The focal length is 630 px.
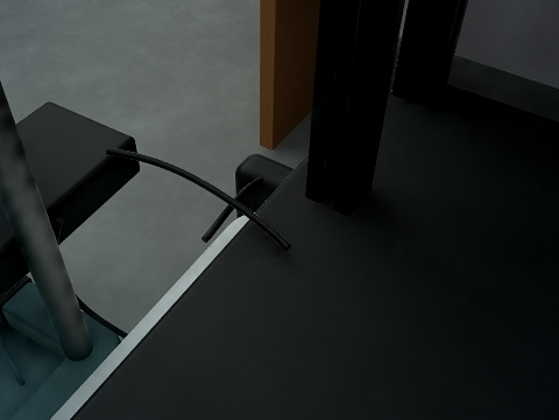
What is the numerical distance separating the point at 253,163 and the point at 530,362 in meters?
0.262

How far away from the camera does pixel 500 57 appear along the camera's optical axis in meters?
1.142

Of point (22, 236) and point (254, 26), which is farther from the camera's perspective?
point (254, 26)

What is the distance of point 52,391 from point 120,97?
647 mm

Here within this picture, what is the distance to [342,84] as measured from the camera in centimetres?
41.9

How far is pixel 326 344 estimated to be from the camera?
401 mm

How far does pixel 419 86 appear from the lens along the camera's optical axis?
0.581m

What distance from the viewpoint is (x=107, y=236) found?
85.6cm

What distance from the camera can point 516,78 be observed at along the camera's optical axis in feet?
3.733

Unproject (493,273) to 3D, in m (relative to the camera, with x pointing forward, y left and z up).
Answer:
(0.445, -0.150, -0.045)

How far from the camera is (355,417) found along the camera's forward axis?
1.208 feet

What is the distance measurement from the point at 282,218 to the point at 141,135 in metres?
0.586

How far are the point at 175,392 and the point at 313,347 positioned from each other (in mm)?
90

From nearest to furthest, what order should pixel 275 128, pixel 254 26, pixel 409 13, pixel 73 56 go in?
pixel 409 13
pixel 275 128
pixel 73 56
pixel 254 26

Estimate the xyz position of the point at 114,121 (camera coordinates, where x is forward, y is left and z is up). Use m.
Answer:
(1.026, 0.268, 0.143)

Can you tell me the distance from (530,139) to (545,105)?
23.55 inches

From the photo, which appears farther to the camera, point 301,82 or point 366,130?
point 301,82

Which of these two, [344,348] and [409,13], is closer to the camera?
[344,348]

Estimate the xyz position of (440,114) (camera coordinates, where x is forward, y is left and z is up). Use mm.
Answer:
(569, -145, 85)

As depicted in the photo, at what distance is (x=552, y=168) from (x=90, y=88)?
0.810 meters

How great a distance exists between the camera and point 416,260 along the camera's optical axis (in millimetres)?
451

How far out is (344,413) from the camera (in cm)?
37.0

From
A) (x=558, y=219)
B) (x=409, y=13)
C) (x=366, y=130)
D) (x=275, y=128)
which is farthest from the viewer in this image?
(x=275, y=128)
